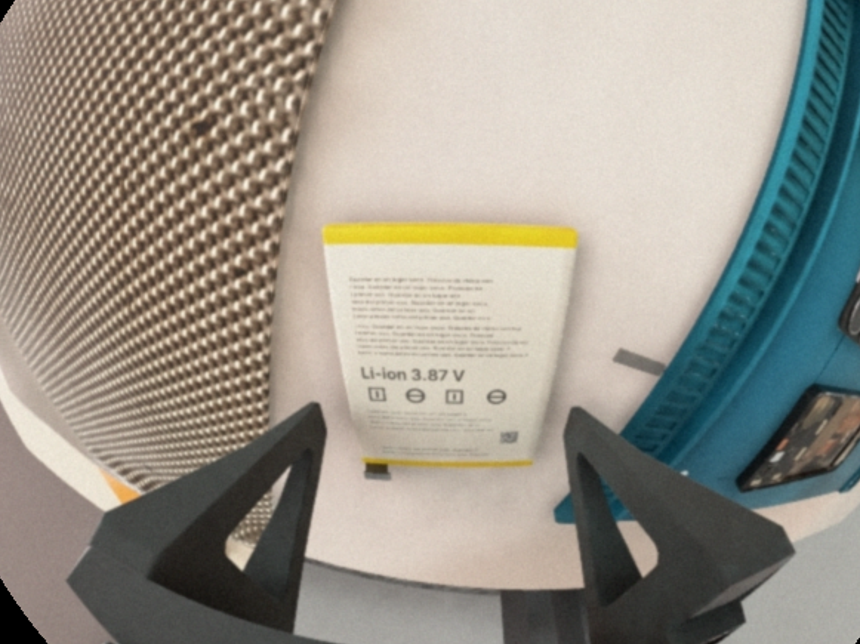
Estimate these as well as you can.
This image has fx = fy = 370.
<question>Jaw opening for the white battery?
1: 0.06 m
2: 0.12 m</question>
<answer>1</answer>
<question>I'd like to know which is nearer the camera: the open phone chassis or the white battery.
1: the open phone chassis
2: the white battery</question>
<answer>2</answer>
